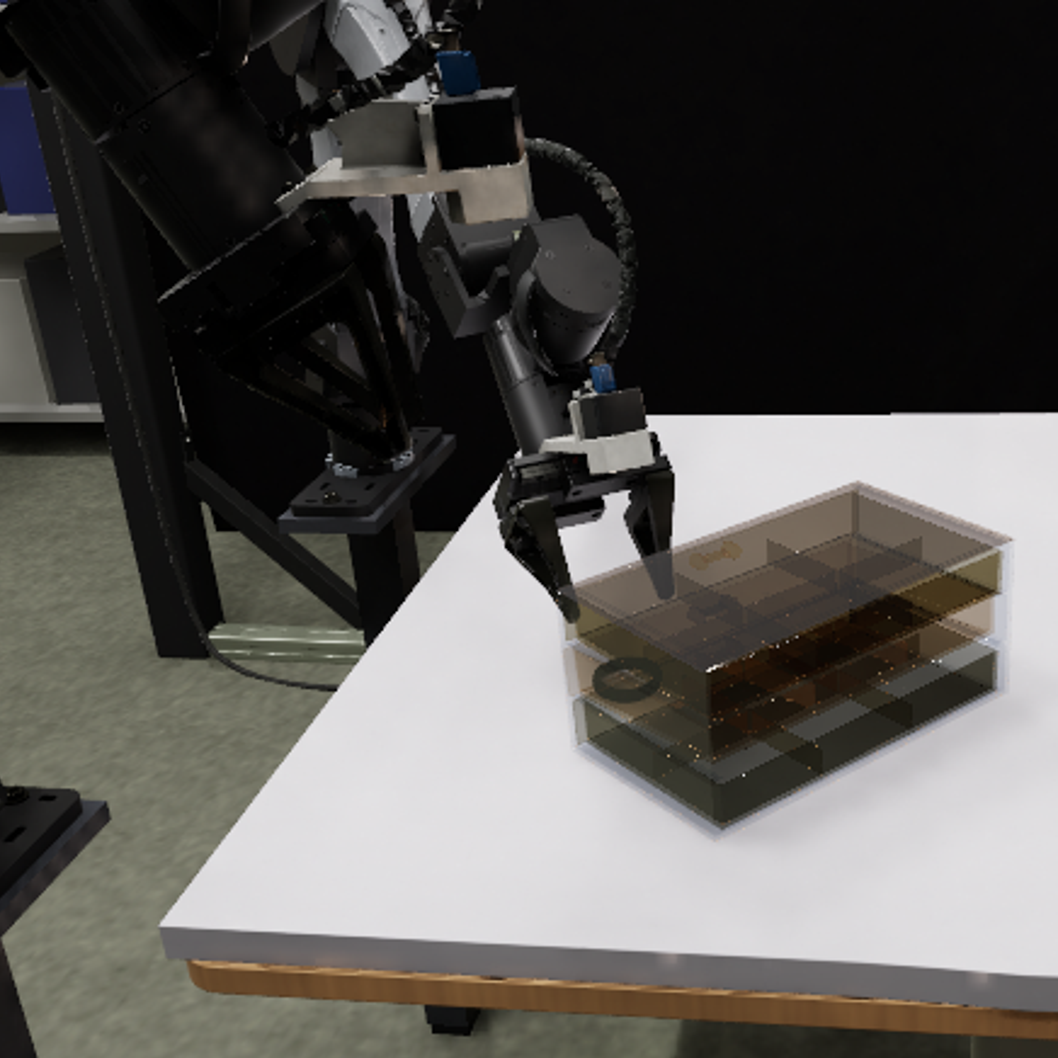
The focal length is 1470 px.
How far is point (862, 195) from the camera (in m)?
2.040
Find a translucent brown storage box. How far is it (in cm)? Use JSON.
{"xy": [666, 641], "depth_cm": 76.0}
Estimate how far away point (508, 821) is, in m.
0.801
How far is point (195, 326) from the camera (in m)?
2.312
